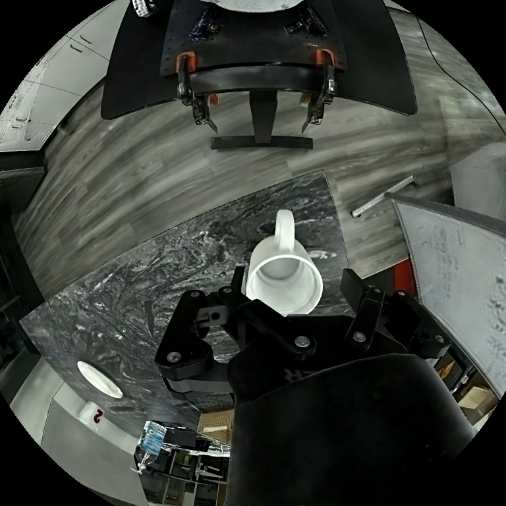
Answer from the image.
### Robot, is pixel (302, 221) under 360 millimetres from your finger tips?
Yes

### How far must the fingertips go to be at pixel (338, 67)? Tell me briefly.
Around 321 millimetres to pixel (338, 67).

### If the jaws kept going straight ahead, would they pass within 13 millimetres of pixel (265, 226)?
No

